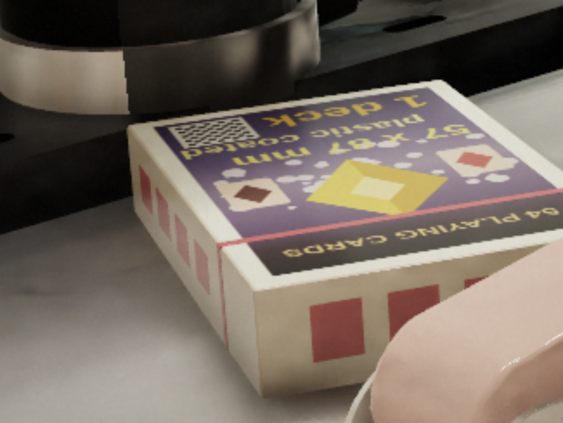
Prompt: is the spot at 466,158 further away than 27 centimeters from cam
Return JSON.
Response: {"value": true}

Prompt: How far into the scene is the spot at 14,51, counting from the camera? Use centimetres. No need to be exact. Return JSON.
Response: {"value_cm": 46}

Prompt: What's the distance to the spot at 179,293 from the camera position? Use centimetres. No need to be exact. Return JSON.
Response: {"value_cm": 39}

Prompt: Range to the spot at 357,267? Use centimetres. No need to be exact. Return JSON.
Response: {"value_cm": 35}

